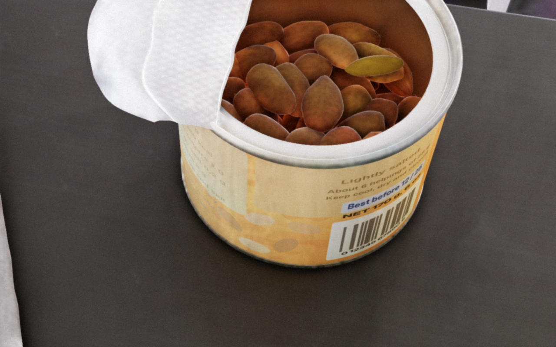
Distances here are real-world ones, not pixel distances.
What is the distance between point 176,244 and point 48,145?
0.060 meters

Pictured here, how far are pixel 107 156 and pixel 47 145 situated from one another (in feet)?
0.069

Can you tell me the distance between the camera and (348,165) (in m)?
0.243

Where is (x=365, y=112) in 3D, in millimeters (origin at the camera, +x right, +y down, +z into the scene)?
(27, -19, 282)

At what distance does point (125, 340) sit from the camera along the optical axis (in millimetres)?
278

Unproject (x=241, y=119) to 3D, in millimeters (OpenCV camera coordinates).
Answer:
(-11, -17, 282)

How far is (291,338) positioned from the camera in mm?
281

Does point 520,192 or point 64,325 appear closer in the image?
point 64,325

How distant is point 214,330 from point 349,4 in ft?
0.381

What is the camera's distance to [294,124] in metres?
0.292

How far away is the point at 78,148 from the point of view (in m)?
0.316

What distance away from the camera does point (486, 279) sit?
0.294 metres

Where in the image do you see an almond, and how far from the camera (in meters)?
(280,93), 0.280 meters

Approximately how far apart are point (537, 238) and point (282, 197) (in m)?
0.097

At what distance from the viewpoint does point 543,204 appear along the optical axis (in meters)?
0.311

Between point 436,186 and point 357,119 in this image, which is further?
point 436,186

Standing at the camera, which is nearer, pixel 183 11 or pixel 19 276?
pixel 183 11

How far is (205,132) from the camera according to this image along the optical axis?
25.5 cm
